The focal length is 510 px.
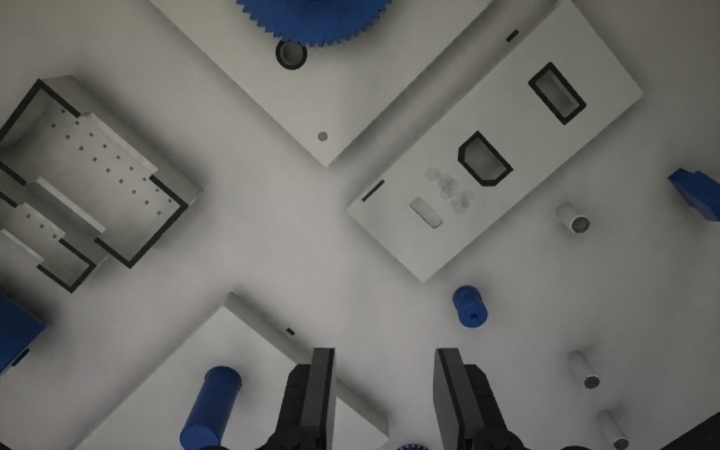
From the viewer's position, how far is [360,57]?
0.609 ft

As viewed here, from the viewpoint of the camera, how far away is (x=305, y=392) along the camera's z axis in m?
0.147

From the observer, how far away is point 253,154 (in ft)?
0.682

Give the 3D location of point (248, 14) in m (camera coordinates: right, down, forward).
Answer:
(-0.040, -0.075, 0.180)

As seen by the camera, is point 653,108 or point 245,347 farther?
point 245,347

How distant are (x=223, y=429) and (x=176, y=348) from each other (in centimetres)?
4.8

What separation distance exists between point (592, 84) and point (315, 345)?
162 mm

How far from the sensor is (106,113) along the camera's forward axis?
0.644ft

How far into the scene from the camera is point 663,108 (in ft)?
0.657

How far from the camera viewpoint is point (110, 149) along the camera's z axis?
0.667 feet

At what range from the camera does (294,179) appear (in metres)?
0.212

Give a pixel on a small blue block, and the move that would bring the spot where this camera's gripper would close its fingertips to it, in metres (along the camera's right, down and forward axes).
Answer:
[686, 181], offset (0.119, -0.067, 0.037)

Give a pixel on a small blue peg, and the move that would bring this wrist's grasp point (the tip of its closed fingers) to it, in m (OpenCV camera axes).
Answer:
[471, 303], offset (0.039, -0.017, 0.053)

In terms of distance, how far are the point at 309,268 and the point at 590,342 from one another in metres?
0.136

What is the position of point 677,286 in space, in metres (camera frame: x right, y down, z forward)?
(0.143, 0.028, 0.229)

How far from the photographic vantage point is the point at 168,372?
23.0 centimetres

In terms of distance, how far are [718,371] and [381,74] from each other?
21.6cm

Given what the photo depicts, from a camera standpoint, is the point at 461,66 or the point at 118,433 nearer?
the point at 461,66

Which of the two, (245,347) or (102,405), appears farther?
(102,405)
